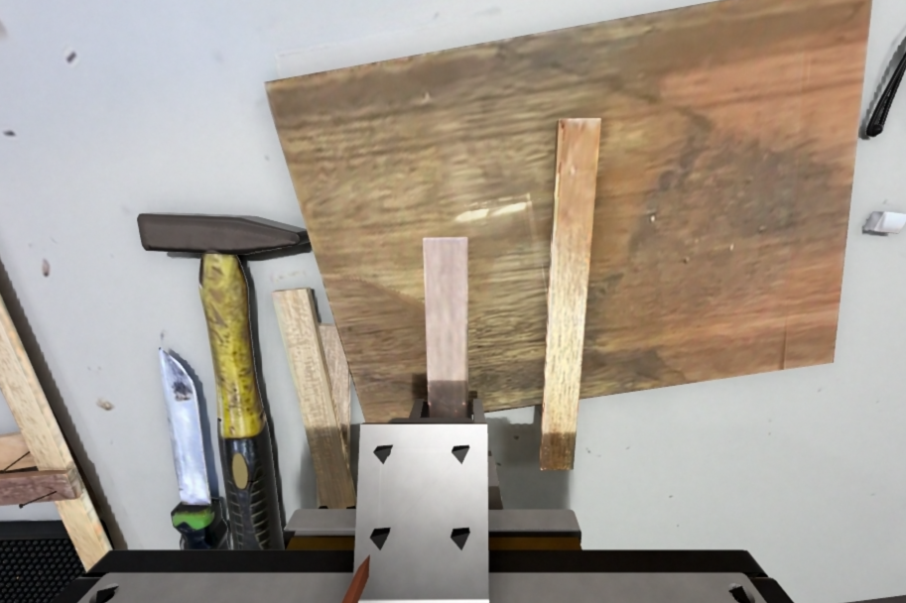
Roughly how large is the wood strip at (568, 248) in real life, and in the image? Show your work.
True span ≈ 19.9 cm
Endpoints: (551, 469), (579, 118)
Span in the image = √((579 − 551)² + (469 − 118)²) = 352 px
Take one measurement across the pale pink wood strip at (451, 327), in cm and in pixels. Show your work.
True span ≈ 1.9 cm
Endpoints: (425, 327), (468, 327)
Span in the image = 468 − 425 = 43 px
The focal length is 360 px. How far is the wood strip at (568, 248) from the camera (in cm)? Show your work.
Depth = focal length × true span / span in the image = 360 × 19.9 / 352 = 20.4 cm
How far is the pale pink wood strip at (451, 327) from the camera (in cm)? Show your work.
Depth = focal length × true span / span in the image = 360 × 1.9 / 43 = 15.9 cm
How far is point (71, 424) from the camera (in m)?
0.248
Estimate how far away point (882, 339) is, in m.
0.235
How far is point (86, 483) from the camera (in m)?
0.258
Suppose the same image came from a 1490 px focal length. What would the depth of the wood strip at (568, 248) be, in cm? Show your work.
Depth = focal length × true span / span in the image = 1490 × 19.9 / 352 = 84.2 cm
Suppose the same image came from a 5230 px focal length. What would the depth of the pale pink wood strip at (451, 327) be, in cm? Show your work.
Depth = focal length × true span / span in the image = 5230 × 1.9 / 43 = 231.1 cm
